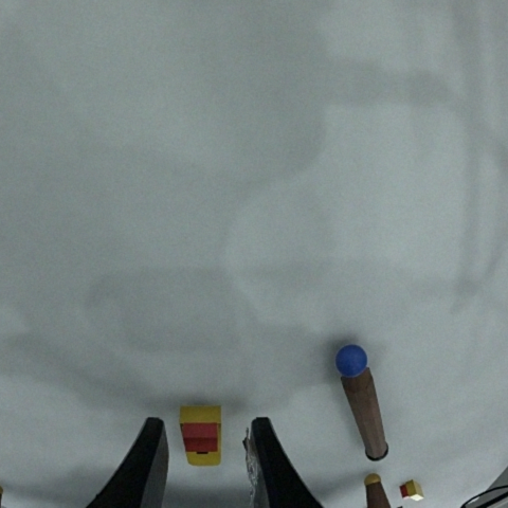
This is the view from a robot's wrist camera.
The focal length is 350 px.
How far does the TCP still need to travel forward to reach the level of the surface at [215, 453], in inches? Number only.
0.5
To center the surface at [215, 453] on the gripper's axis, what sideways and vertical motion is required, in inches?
right by 0.1 and down by 1.2
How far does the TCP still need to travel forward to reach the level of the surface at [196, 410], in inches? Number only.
0.4
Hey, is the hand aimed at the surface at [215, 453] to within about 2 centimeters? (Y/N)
N
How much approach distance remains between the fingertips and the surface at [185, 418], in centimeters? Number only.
0.6
